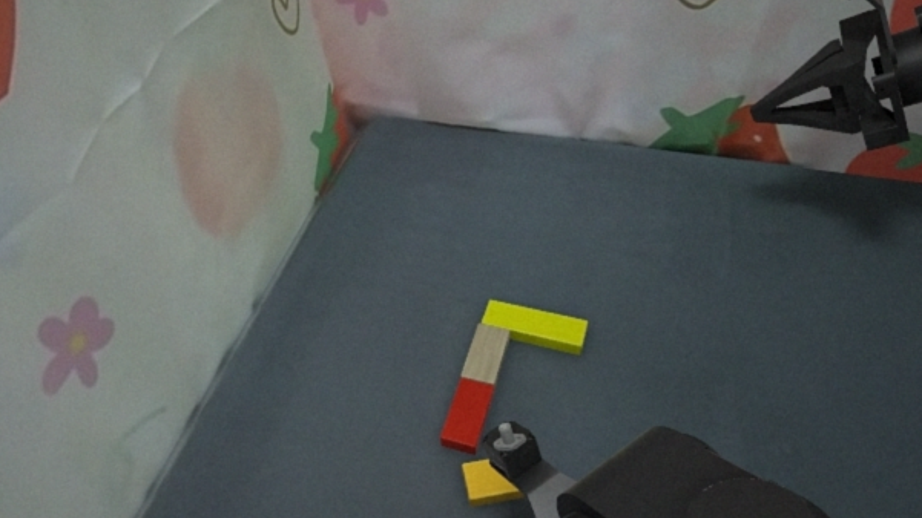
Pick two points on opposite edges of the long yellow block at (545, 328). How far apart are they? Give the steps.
True size ≈ 9.1 cm
Edges: (485, 315), (584, 338)
Size in the image = √((584 − 485)² + (338 − 315)²) = 102 px
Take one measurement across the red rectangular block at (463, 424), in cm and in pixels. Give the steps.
True size ≈ 6.3 cm
Edges: (456, 450), (477, 381)
Size in the image = √((477 − 456)² + (450 − 381)²) = 72 px
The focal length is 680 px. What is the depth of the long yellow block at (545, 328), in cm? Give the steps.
Depth = focal length × true size / size in the image = 680 × 9.1 / 102 = 60.7 cm
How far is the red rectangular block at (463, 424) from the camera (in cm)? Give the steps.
Depth = focal length × true size / size in the image = 680 × 6.3 / 72 = 59.5 cm
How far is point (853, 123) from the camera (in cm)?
54.2
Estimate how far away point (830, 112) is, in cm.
56.1
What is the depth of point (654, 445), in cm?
30.5
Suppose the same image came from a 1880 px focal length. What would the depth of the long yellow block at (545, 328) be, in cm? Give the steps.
Depth = focal length × true size / size in the image = 1880 × 9.1 / 102 = 167.7 cm
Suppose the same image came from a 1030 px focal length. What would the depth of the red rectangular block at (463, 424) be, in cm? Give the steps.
Depth = focal length × true size / size in the image = 1030 × 6.3 / 72 = 90.1 cm
